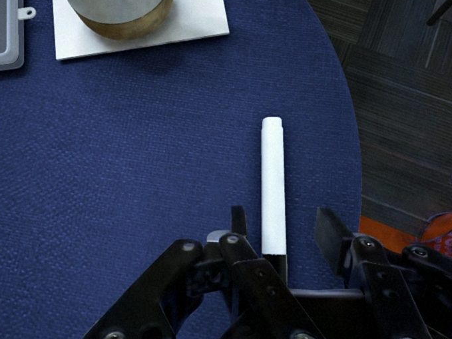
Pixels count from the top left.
[request] The spot at pixel (228, 181): still ahead of the fingertips after they advance 3 cm in the direction they face?
[reply] yep
[request] Which direction and how far sideways to align the fingertips with the spot at pixel (8, 260)?
[reply] left: 20.3 cm
[request] Relative distance to fingertips: is the spot at pixel (170, 95) or the white marker near (268, 232) closer?
[reply] the white marker near (268, 232)
[request] Where does the spot at pixel (228, 181) sit, left or right, with respect to the gripper?
[reply] left
[request] What's the vertical misalignment between the gripper heading and the spot at pixel (8, 260), seen in the wrist cam?
[reply] down: 5.5 cm
[request] Ignoring left-right and up-down, how far ahead of the fingers along the tool axis is the spot at pixel (8, 260)?
[reply] 3.3 cm
